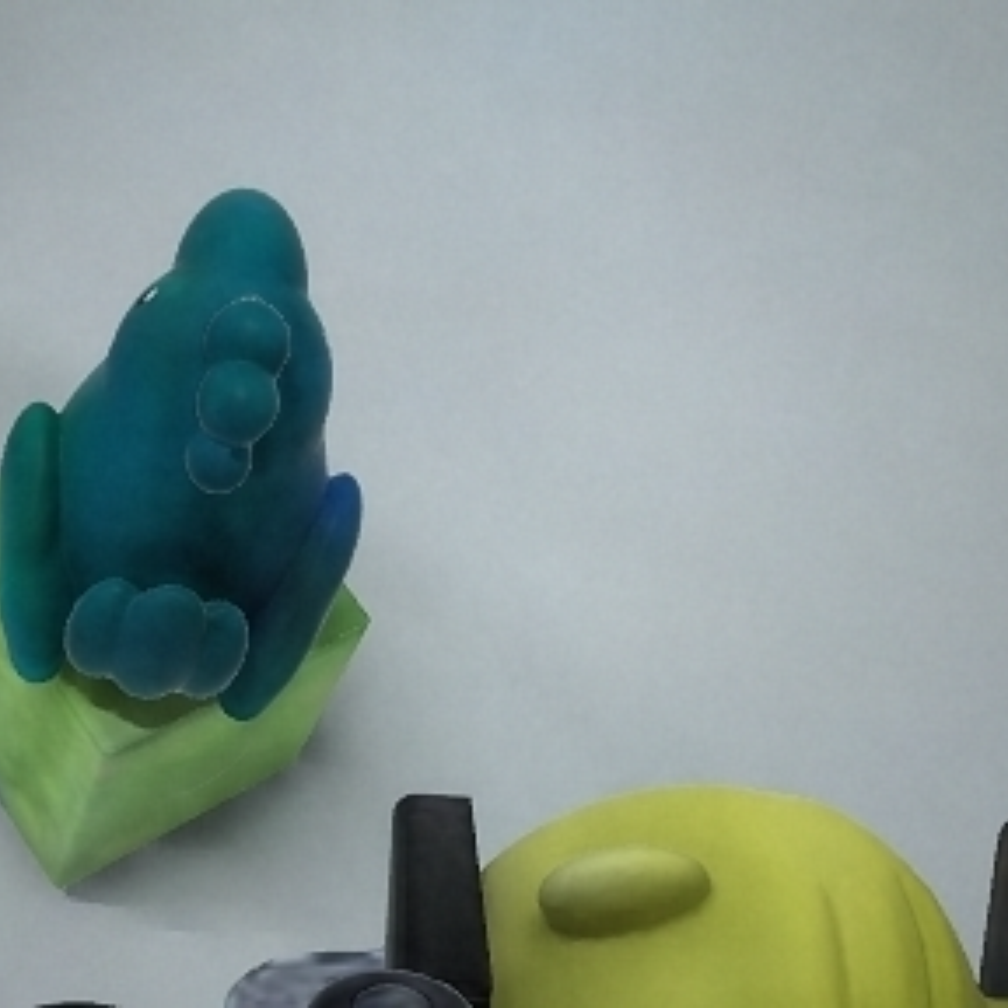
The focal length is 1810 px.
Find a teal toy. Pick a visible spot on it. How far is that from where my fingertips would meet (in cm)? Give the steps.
Where the fingertips would meet: pixel (720, 888), depth ≈ 16.9 cm
Teal toy: pixel (218, 418), depth ≈ 24.4 cm
Ahead = object depth - fingertip depth = 24.4 - 16.9 = 7.5 cm
Right of the fingertips ≈ -5.7 cm
Down from the fingertips ≈ -4.8 cm
Total distance = √(ahead² + right² + down²) = √(7.5² + (-5.7)² + (-4.8)²) = 10.6 cm
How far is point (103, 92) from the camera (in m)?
0.44
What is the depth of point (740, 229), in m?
0.49
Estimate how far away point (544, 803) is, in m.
0.37
